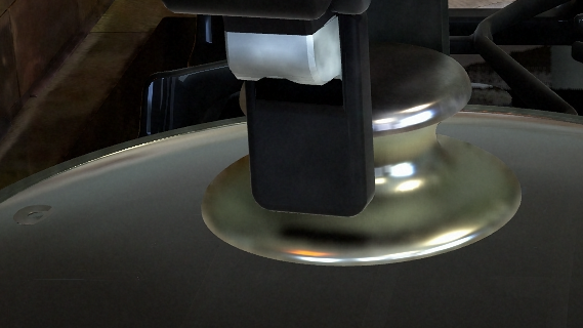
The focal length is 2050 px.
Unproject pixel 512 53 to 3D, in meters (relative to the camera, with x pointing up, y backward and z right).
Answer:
(0.050, -0.920, 0.100)

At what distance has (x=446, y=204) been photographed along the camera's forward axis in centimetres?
37.4

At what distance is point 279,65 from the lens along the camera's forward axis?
0.341m

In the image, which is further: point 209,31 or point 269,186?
point 209,31

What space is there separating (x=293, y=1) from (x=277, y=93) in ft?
0.153

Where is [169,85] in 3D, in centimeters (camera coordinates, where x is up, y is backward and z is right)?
(2.9, -75.9, -4.5)

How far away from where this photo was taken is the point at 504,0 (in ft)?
3.132

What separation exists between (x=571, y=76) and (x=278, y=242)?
1.763ft

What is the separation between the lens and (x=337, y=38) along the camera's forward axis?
34.7cm

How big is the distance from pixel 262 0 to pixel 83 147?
1.727 feet

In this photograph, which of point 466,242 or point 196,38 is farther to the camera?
point 196,38

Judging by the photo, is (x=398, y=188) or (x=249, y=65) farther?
(x=398, y=188)

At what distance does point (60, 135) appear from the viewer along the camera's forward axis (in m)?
0.870

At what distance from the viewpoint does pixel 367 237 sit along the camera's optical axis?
366 millimetres

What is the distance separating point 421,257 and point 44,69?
0.592 meters

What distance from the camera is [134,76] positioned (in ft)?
3.016

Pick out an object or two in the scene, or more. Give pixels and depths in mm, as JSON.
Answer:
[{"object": "grate", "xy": [559, 15], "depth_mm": 884}]

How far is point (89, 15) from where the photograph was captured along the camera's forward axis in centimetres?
101.3
